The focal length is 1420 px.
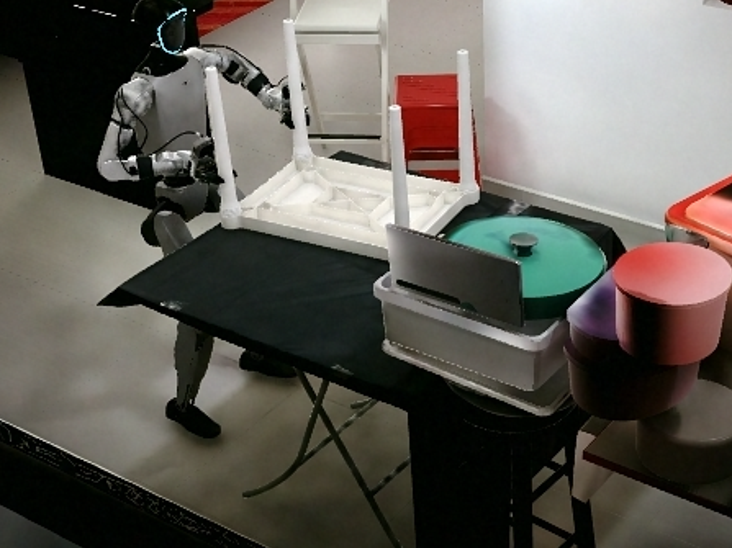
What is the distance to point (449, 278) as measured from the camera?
2873 mm

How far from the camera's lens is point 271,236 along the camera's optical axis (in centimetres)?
376.2

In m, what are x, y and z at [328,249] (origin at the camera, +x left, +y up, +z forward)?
(0.097, 0.064, 3.682)

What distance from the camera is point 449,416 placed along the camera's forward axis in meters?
3.209

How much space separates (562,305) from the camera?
283.7 centimetres

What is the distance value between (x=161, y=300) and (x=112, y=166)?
18.90 inches

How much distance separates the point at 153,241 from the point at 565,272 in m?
1.514

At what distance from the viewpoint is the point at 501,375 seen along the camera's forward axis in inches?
114.70

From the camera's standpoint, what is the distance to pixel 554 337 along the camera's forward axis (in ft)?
9.334

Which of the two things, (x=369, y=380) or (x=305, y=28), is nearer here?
(x=369, y=380)

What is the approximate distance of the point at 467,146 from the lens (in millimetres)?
3750

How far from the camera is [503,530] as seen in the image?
364.0 centimetres

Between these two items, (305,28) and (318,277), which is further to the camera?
(305,28)

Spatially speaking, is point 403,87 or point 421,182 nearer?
point 421,182

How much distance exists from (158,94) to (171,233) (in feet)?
1.319

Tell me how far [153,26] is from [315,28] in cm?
153.3

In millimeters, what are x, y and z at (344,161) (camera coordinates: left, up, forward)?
(61, 327, 4113)

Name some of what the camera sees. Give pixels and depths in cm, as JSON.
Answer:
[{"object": "black furniture", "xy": [495, 532], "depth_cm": 351.5}, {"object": "flat rectangular panel", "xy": [439, 257], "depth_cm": 286.3}, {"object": "red stool", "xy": [424, 156], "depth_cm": 554.4}, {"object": "white high chair", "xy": [354, 13], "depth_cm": 530.5}]
